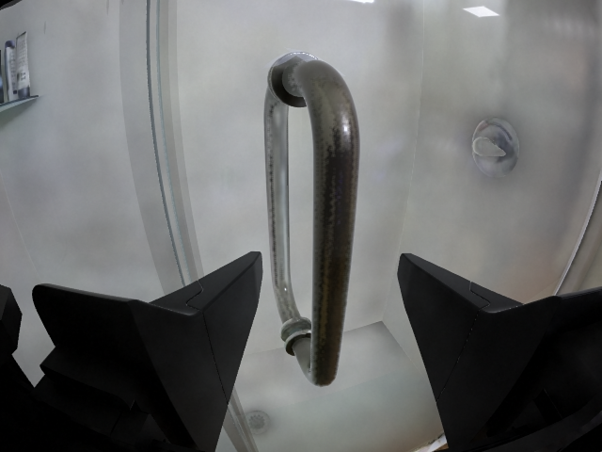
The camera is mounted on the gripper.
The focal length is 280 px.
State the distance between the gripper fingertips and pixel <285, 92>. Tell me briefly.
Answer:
roughly 9.2cm
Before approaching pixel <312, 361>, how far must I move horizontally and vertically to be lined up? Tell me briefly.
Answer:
Shift 0.5cm left and 8.5cm down.
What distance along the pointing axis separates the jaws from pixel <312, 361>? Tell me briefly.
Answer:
2.7cm ahead.
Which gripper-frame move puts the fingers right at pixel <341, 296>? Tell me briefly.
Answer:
Pixel <341, 296> is 0.7cm right, 2.6cm down and 1.7cm forward.
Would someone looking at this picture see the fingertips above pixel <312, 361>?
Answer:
Yes.
